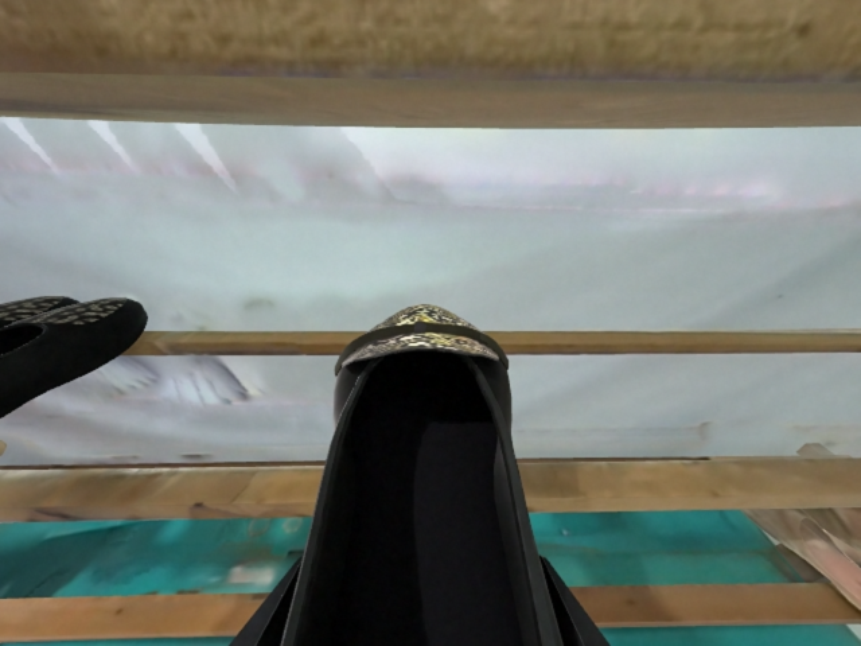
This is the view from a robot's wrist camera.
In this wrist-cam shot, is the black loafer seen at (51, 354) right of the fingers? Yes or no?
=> no
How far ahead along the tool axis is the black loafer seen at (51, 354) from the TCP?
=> The black loafer seen at (51, 354) is 0.184 meters ahead.
